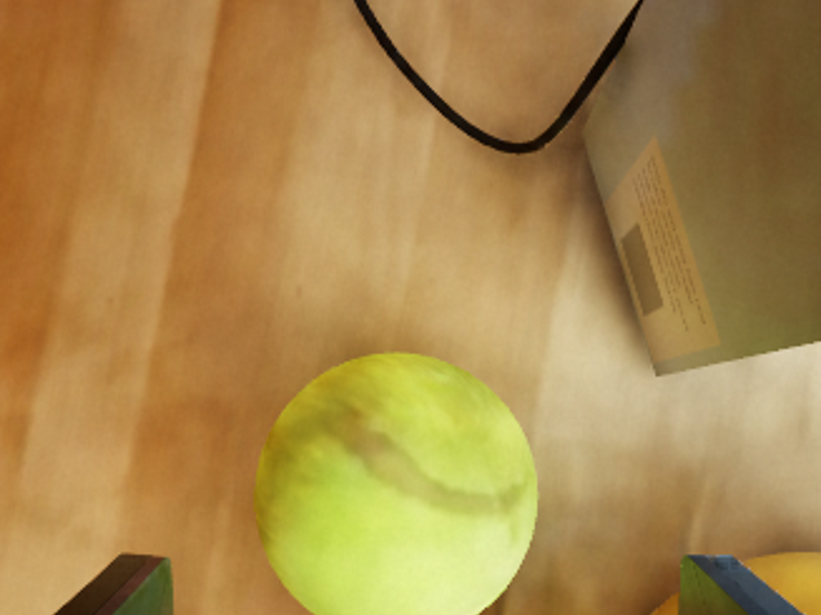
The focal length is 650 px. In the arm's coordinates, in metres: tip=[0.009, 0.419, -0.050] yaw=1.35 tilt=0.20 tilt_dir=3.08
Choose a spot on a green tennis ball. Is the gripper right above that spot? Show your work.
Green tennis ball: pixel (435, 493)
Where the gripper would land: (425, 573)
Gap right in the picture ≈ 0.003 m
Gap up in the picture ≈ 0.015 m
Picture right, in the arm's axes = (cos(yaw), sin(yaw)) = (cos(1.35), sin(1.35)) = (0.219, 0.976)
Picture up, in the arm's axes = (-sin(yaw), cos(yaw)) = (-0.976, 0.219)
Move = gap right × picture right + gap up × picture up = 0.003 × (0.219, 0.976) + 0.015 × (-0.976, 0.219) = (-0.014, 0.006) m
Target = tip + move = (0.009, 0.419) + (-0.014, 0.006) = (-0.005, 0.425) m
Distance to move = √((-0.014)² + 0.006²) = 0.015 m
Lined up (within 0.02 m)? 0.015 < 0.02, so yes
